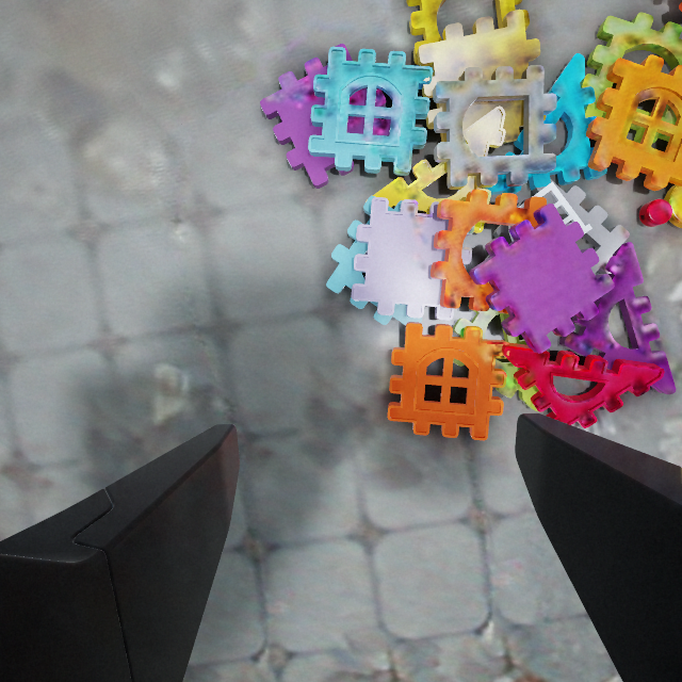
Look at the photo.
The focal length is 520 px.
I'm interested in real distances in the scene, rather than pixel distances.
Between the spot at pixel (x=11, y=455) and the spot at pixel (x=581, y=198), the distance is 31.0cm.
From the spot at pixel (x=116, y=64) to the spot at pixel (x=436, y=649) it is 33.3cm.
The camera sees the spot at pixel (x=116, y=64) at a depth of 25.4cm.
Seen from the camera, the spot at pixel (x=436, y=649) lies at a depth of 26.1cm.
The estimated distance from the spot at pixel (x=347, y=142) to the spot at pixel (x=236, y=296) is 9.1cm.
The spot at pixel (x=347, y=142) lies at roughly 23.9cm from the camera.
Measured from the camera, the spot at pixel (x=366, y=596) is 26.1cm away.
Looking through the camera, the spot at pixel (x=581, y=198) is about 24.3cm away.
